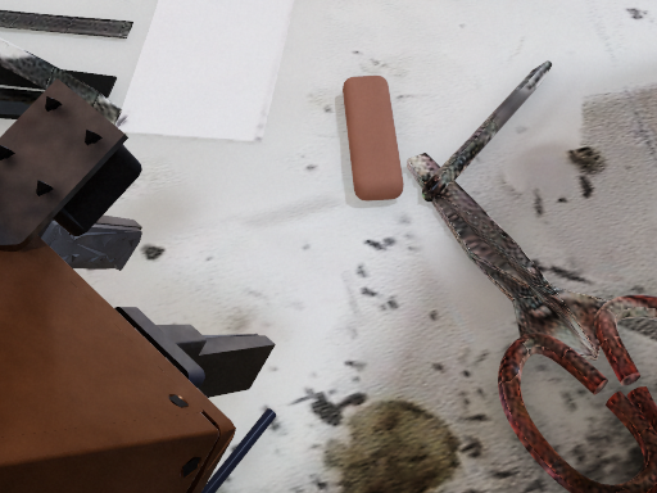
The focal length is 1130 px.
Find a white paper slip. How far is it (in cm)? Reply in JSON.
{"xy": [209, 81], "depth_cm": 60.3}
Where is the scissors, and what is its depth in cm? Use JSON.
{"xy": [543, 326], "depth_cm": 48.9}
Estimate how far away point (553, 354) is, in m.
0.473
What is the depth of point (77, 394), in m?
0.211
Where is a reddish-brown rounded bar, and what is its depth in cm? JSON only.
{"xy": [379, 173], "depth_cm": 53.7}
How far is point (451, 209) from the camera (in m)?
0.532
